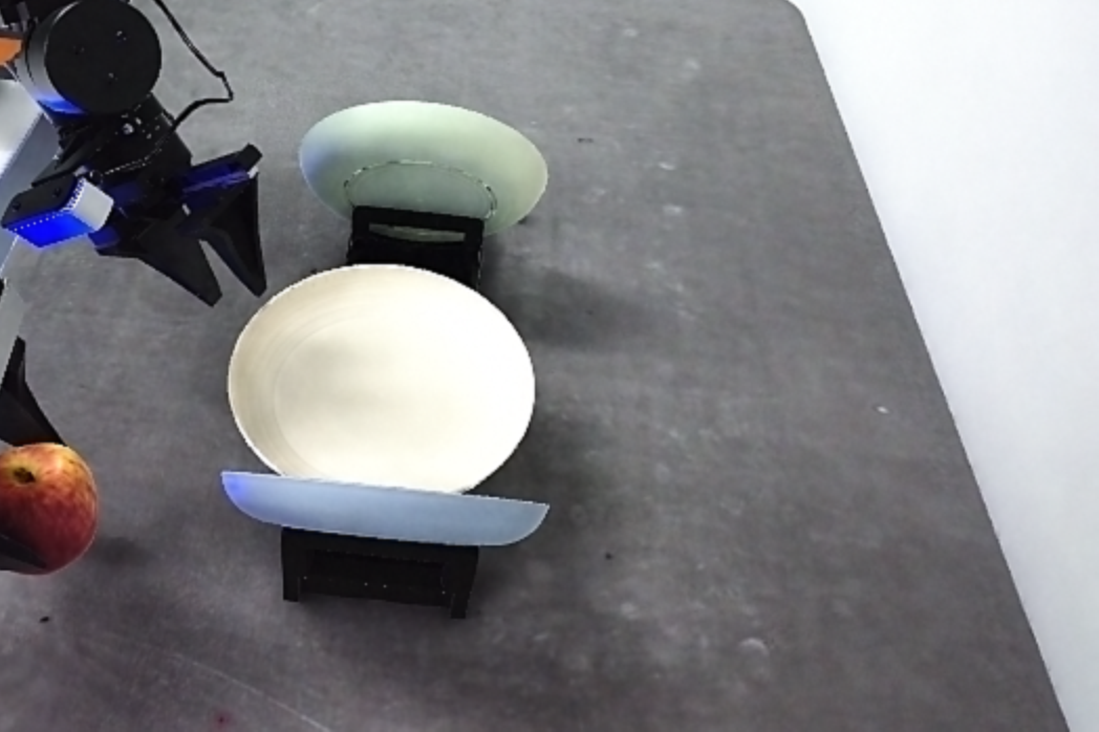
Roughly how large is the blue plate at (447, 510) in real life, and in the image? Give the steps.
True span ≈ 17.4 cm
Opposite edges: (228, 496), (536, 527)
Apparent span = √((536 - 228)² + (527 - 496)²) = 310 px
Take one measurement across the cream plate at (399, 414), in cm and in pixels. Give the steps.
True span ≈ 20.0 cm
Opposite edges: (230, 359), (534, 390)
Apparent span = √((534 - 230)² + (390 - 359)²) = 306 px
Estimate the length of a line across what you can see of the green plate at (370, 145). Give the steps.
True span ≈ 19.0 cm
Opposite edges: (300, 152), (547, 179)
Apparent span = √((547 - 300)² + (179 - 152)²) = 248 px
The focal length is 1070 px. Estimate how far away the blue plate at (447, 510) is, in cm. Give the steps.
Depth = focal length × true span / apparent span = 1070 × 17.4 / 310 = 60.1 cm
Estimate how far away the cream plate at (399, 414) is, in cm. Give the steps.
Depth = focal length × true span / apparent span = 1070 × 20.0 / 306 = 69.9 cm
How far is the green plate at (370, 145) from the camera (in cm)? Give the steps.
Depth = focal length × true span / apparent span = 1070 × 19.0 / 248 = 82.0 cm
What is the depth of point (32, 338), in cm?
82.9
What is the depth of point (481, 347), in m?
0.745
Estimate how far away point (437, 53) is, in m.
1.153
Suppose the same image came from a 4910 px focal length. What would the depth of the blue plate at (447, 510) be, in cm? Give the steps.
Depth = focal length × true span / apparent span = 4910 × 17.4 / 310 = 275.6 cm
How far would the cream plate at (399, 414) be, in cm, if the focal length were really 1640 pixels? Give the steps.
Depth = focal length × true span / apparent span = 1640 × 20.0 / 306 = 107.2 cm
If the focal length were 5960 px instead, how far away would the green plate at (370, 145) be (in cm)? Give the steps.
Depth = focal length × true span / apparent span = 5960 × 19.0 / 248 = 456.6 cm
